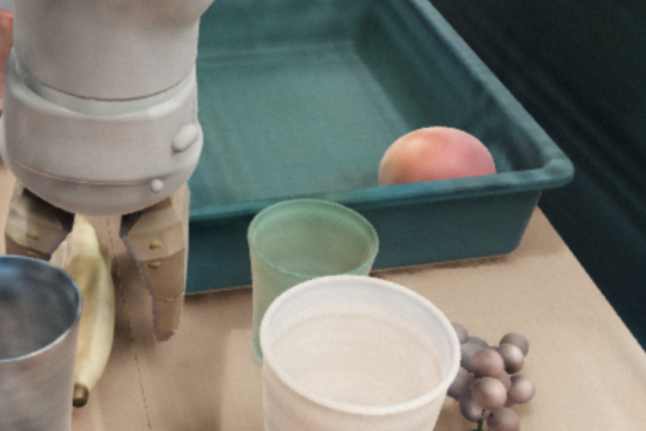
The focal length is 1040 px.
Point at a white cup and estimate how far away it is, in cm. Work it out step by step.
Position in the image: (350, 409)
Endpoints: (263, 404), (445, 395)
Apparent size = sqrt((445 - 263)**2 + (404 - 395)**2) = 182 px
Physical size ~ 8.0 cm
Distance = focal length * physical size / apparent size = 1040 * 8.0 / 182 = 45.7 cm
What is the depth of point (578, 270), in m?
0.67
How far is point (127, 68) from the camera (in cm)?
43.6
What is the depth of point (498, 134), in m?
0.69
